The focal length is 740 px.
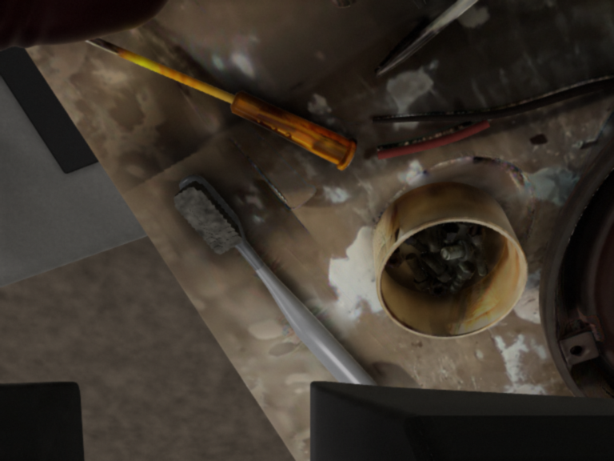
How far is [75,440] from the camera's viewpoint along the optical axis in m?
0.10

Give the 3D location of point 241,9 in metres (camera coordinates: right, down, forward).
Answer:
(-0.024, -0.080, 0.269)

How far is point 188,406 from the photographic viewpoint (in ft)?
4.78

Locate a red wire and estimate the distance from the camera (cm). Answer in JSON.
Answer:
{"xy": [410, 148], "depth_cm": 29.4}

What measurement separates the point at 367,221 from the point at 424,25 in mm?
87

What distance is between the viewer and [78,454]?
3.88 inches

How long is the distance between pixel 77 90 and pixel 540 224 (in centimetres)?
19.9

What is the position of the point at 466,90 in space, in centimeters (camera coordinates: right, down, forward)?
(6.2, -5.4, 28.5)

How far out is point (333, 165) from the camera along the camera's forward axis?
0.30m

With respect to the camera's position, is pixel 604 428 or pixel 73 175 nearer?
pixel 604 428

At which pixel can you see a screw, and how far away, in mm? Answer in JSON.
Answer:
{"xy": [443, 272], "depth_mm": 319}

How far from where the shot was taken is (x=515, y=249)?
0.30 meters

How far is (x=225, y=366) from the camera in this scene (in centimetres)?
139.8

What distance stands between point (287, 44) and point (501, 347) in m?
0.18

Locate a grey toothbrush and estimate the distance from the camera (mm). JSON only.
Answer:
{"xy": [213, 229], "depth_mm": 302}

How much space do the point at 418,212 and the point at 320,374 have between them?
0.12 metres

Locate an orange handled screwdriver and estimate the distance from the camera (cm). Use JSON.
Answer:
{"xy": [312, 139], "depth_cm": 28.5}

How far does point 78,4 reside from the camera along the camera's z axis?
0.671 feet

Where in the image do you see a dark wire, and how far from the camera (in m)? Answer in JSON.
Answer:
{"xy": [576, 90], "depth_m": 0.281}

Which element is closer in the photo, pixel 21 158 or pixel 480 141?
pixel 480 141

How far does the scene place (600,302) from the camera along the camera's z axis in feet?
0.95

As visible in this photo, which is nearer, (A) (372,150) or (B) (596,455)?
(B) (596,455)
